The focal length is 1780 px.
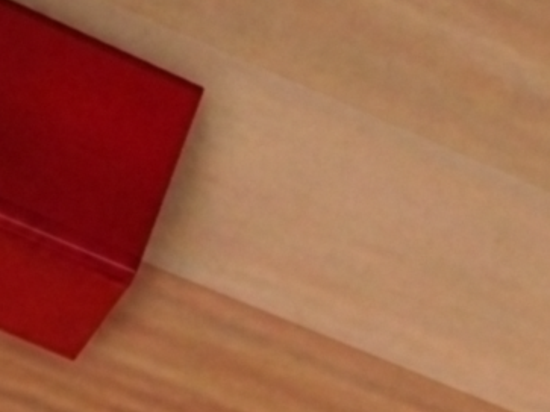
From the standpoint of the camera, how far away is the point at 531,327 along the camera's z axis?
226mm

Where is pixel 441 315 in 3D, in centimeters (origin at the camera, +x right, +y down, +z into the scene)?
(2.1, 1.4, 22.4)

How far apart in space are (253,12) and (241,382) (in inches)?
1.87

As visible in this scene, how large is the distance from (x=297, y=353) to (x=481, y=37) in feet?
0.151

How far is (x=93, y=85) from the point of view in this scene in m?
0.208

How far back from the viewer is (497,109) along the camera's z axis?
0.217 m

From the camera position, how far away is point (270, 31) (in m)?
0.213

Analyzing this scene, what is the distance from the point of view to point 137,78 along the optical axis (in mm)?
210

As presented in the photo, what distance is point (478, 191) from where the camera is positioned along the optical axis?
0.722 feet

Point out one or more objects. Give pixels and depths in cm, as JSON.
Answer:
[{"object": "red block", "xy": [26, 255], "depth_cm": 20.1}]

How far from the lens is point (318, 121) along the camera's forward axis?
216 millimetres

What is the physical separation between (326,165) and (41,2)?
0.130 ft

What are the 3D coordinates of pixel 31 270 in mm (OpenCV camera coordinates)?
(-28, 7, 204)

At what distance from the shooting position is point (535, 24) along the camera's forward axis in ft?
0.703
